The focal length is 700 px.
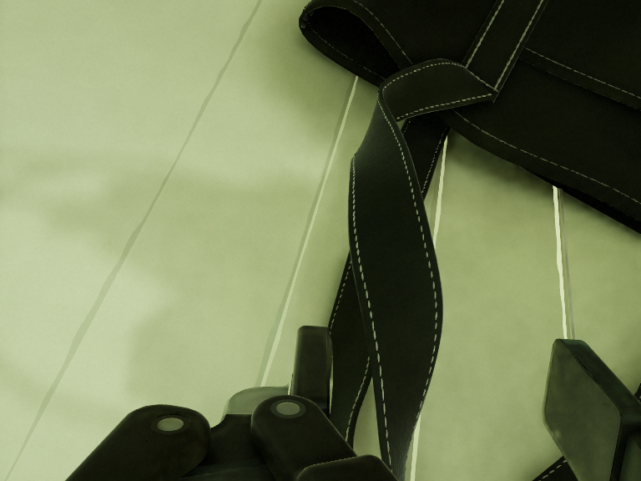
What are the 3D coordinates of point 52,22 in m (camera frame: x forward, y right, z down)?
(0.462, -0.177, -0.143)

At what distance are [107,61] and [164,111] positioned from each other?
0.057 meters

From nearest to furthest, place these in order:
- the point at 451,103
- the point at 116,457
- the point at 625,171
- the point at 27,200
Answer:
the point at 116,457, the point at 27,200, the point at 451,103, the point at 625,171

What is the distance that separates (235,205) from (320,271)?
0.204ft

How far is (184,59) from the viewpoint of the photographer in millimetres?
473

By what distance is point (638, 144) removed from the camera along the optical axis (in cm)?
47.5

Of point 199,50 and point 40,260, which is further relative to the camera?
point 199,50

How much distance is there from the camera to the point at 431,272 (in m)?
0.263

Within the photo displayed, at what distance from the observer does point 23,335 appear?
1.016ft

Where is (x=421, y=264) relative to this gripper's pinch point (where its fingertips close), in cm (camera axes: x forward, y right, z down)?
(9.7, 1.1, -2.1)

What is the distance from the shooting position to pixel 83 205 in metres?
0.367

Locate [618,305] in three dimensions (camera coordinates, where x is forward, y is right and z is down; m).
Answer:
(0.424, 0.180, 0.039)

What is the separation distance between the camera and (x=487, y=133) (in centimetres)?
44.9

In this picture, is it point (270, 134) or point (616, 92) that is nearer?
point (270, 134)

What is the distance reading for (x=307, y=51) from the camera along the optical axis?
1.704 feet

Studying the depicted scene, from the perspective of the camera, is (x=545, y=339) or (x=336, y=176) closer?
(x=545, y=339)

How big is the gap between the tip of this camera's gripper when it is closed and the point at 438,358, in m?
0.199

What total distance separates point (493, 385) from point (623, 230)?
183 millimetres

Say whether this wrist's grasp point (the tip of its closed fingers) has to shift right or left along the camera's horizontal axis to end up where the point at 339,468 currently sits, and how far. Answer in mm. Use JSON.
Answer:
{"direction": "left", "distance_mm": 24}

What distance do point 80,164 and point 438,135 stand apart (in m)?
0.237

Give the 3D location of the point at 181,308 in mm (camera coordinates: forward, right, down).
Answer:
(340, -67, 33)

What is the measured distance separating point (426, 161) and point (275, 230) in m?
0.125

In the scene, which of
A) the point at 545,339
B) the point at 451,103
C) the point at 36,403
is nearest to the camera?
the point at 36,403

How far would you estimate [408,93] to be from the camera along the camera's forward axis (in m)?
0.410

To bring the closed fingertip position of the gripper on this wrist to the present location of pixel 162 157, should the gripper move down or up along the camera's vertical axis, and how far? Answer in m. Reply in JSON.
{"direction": "up", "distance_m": 0.078}

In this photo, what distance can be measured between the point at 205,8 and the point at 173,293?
266mm

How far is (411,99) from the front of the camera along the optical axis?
41.4 cm
